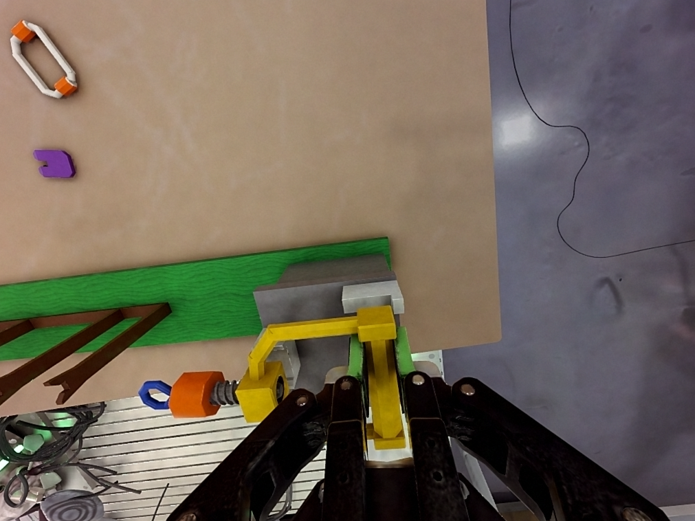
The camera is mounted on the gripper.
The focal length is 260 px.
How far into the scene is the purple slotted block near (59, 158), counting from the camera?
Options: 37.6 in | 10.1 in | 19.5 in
10.1 in

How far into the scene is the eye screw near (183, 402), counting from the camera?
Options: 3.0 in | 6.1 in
6.1 in

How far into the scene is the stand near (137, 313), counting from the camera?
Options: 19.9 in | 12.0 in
12.0 in

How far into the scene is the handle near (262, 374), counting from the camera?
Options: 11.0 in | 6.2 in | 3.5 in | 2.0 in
6.2 in

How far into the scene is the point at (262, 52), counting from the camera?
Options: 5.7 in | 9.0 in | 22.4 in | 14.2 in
9.0 in

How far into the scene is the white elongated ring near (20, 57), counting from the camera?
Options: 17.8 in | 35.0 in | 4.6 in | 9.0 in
9.0 in

